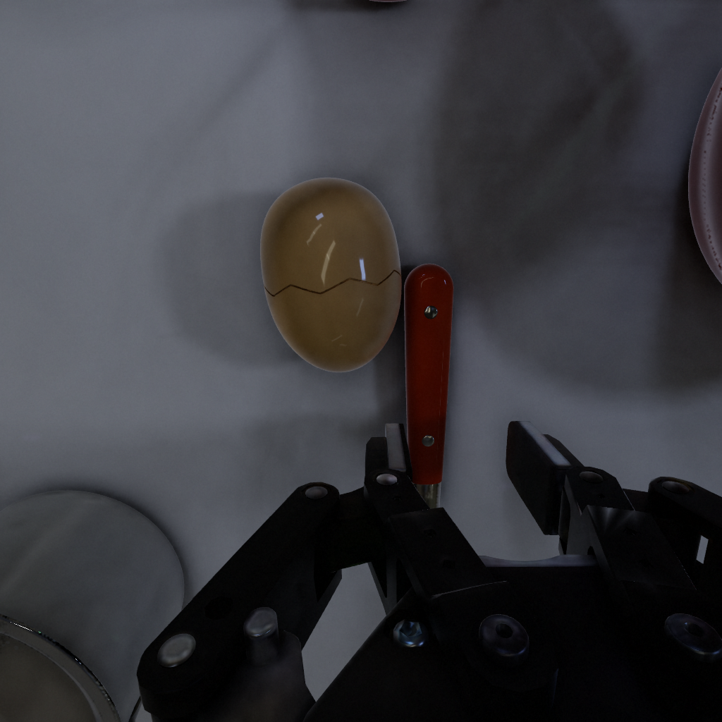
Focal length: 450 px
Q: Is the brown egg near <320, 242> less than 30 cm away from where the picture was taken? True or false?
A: true
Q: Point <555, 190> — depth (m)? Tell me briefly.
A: The z-distance from the camera to point <555, 190> is 0.163 m.
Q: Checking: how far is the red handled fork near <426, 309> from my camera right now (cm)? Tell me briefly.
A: In this image, the depth of the red handled fork near <426, 309> is roughly 15.9 cm.
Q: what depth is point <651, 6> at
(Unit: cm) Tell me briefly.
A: The estimated depth of point <651, 6> from the camera is 14.9 cm.
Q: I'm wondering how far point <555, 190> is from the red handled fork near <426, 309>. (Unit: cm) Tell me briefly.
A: The real-world distance between the red handled fork near <426, 309> and point <555, 190> is approximately 6.5 cm.
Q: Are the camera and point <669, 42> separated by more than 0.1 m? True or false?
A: true
